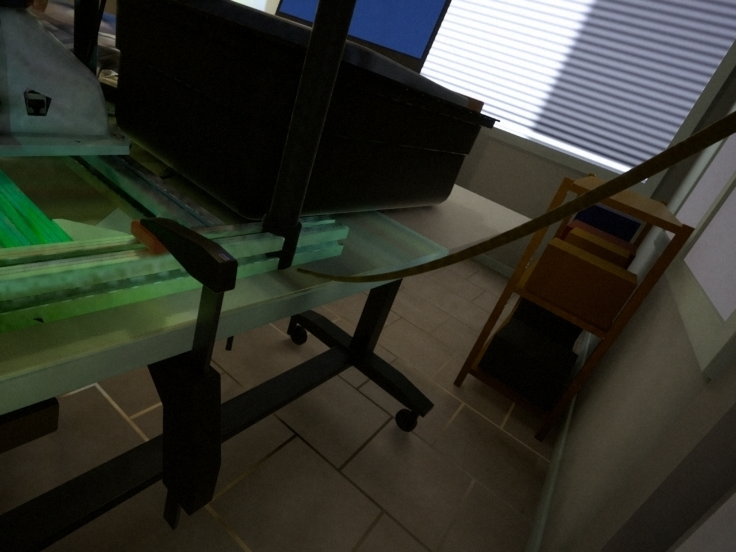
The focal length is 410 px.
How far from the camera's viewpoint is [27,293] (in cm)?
24.6

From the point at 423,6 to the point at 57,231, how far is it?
63.4 centimetres

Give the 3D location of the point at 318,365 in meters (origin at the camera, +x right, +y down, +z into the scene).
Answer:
(-0.151, 0.272, 1.259)

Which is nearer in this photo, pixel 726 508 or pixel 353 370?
pixel 726 508

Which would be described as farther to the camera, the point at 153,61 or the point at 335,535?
the point at 335,535

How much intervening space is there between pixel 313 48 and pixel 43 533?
0.844 metres

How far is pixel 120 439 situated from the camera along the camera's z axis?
3.318ft

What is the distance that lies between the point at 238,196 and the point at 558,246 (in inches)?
49.34

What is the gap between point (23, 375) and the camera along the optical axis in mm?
229

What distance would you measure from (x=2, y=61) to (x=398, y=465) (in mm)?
1222

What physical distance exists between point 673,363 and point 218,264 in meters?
1.006

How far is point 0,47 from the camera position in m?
0.317

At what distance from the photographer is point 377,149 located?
0.587 m

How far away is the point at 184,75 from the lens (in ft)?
1.554

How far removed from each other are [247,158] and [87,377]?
0.901 ft

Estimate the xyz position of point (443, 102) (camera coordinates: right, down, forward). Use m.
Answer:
(0.112, -0.257, 0.612)

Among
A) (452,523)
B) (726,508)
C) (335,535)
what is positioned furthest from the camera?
(452,523)

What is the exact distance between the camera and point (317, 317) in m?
1.464

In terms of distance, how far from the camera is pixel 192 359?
310 millimetres

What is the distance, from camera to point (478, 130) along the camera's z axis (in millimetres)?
795

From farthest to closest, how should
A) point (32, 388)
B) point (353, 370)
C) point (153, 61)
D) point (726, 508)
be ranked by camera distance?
1. point (353, 370)
2. point (726, 508)
3. point (153, 61)
4. point (32, 388)

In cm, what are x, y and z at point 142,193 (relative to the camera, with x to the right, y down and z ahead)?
(-21.6, -7.9, 39.7)

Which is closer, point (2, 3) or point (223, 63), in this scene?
point (2, 3)
